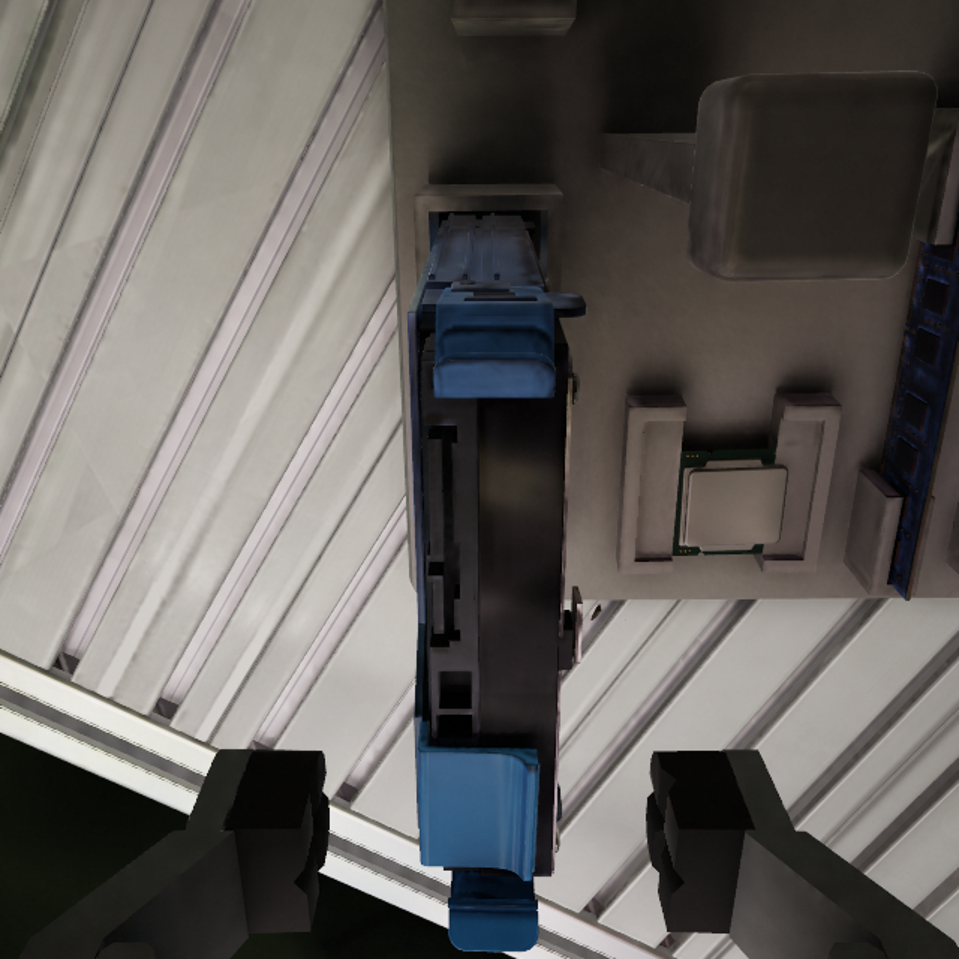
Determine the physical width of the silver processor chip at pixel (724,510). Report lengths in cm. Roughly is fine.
3
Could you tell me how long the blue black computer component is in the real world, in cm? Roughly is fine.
16
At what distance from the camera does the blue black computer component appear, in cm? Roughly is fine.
15
